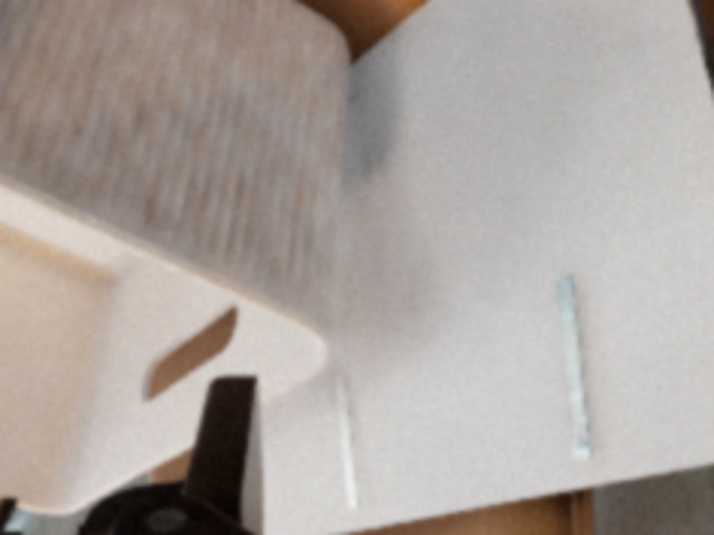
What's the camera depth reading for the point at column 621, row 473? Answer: approx. 33.2 centimeters
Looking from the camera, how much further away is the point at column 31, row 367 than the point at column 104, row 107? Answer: approx. 24.4 centimeters
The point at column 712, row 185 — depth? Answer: approx. 30.7 centimeters
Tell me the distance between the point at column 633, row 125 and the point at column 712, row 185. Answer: approx. 3.6 centimeters
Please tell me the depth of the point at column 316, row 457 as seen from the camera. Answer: approx. 47.9 centimeters
